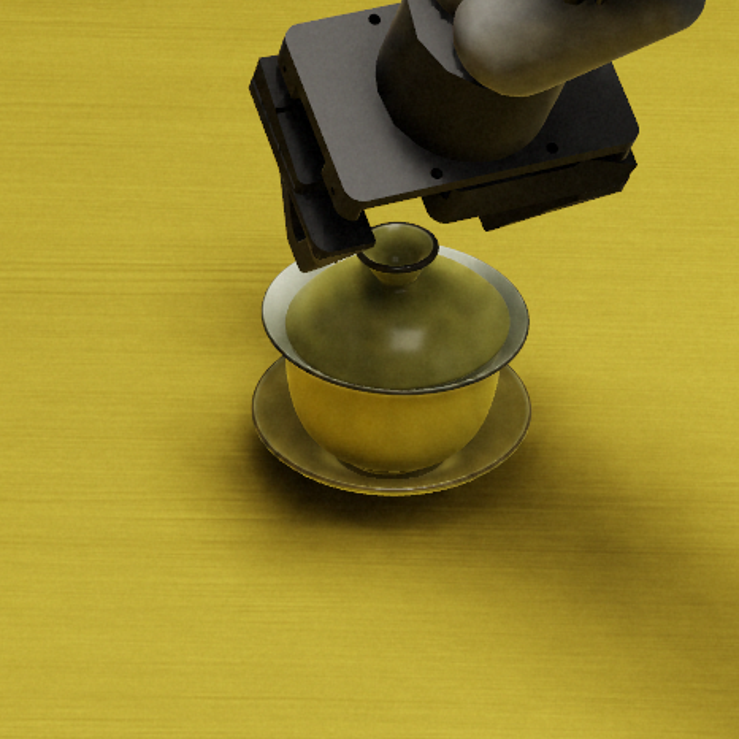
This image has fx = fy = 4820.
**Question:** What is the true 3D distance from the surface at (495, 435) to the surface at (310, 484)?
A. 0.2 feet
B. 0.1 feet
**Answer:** A

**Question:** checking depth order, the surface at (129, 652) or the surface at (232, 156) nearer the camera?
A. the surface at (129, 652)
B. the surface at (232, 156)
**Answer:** A

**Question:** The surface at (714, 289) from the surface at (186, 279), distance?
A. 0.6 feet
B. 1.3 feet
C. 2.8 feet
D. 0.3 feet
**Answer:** A

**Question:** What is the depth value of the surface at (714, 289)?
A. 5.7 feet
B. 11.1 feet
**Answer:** A

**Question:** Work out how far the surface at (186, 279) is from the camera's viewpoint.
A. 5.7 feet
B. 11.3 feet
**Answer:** A

